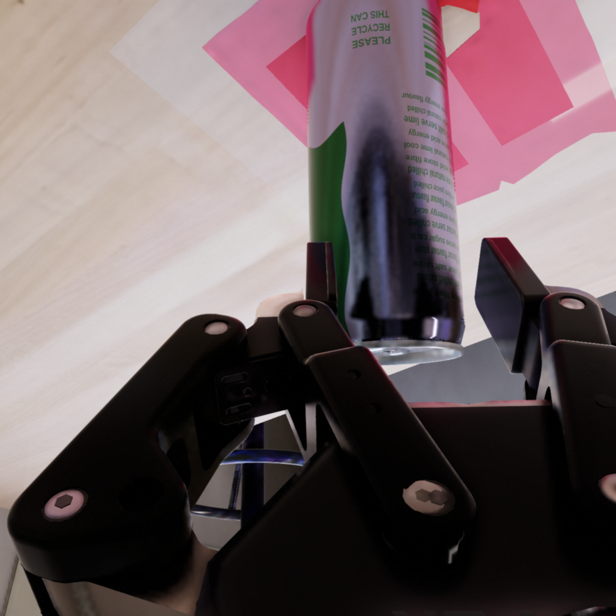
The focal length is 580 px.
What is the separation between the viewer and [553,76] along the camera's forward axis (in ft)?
0.857

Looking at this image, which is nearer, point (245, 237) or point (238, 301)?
point (245, 237)

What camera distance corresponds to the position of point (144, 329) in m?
0.432

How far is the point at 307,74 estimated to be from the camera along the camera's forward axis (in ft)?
0.701

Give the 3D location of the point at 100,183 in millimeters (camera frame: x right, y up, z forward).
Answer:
(-112, 67, 310)

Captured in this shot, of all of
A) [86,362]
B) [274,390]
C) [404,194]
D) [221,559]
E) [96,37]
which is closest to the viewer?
[221,559]

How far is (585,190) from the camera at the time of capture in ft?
1.054

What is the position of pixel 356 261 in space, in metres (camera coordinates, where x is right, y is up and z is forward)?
(0.015, 0.014, 0.179)

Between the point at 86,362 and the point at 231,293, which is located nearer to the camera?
the point at 231,293

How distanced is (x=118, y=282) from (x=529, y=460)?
13.33 inches

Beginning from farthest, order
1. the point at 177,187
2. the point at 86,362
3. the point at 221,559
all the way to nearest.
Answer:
the point at 86,362 → the point at 177,187 → the point at 221,559

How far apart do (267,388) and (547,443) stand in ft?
0.185

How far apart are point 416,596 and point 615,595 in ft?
0.077

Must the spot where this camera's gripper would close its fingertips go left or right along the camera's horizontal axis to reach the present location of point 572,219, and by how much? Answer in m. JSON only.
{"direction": "right", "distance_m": 0.128}

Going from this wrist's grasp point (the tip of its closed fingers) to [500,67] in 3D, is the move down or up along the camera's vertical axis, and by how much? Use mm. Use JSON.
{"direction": "up", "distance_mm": 95}

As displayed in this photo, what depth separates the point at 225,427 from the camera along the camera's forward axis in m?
0.124

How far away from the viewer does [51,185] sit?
311mm

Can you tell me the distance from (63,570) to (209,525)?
1104mm

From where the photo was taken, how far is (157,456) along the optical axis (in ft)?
0.280

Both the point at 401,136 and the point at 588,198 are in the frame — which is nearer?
the point at 401,136

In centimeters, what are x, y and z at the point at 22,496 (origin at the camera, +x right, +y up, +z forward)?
(-3.9, -2.6, 7.9)

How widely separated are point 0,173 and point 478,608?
1.036ft

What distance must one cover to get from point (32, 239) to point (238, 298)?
134mm

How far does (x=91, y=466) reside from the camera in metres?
0.084

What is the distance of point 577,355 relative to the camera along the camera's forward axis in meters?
0.098

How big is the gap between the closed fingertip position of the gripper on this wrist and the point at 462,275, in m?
0.228

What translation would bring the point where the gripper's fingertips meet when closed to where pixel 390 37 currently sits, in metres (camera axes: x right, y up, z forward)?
(-0.001, 0.078, 0.023)
